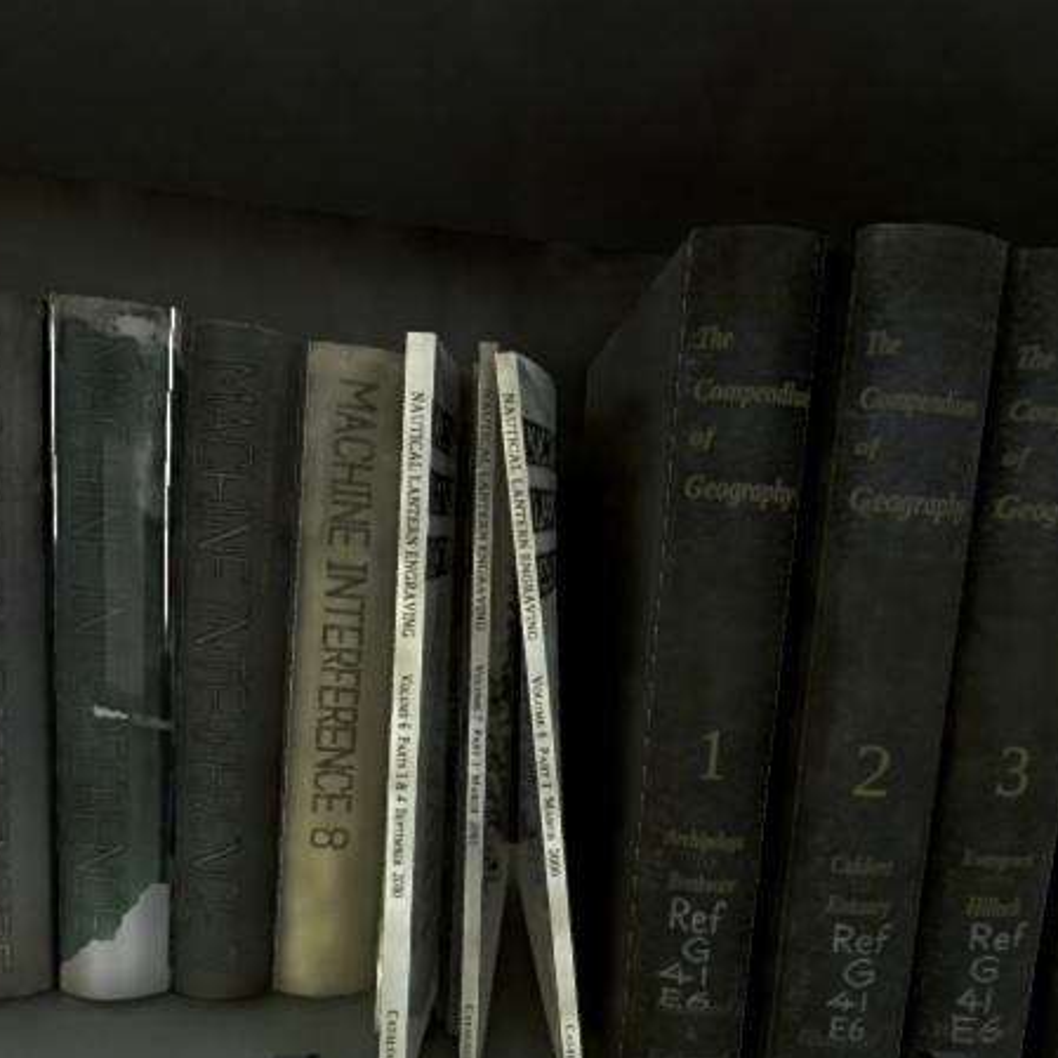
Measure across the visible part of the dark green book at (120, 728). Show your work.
Real span ≈ 25.5 cm
Edges: (120, 299), (120, 1003)
Span in the image = 1003 - 299 = 704 px
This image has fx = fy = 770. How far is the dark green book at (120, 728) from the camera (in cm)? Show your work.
Depth = focal length × real span / span in the image = 770 × 25.5 / 704 = 27.9 cm
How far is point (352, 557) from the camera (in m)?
0.281
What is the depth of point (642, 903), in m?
0.247
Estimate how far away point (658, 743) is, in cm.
24.0
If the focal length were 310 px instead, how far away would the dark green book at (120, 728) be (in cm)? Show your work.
Depth = focal length × real span / span in the image = 310 × 25.5 / 704 = 11.2 cm
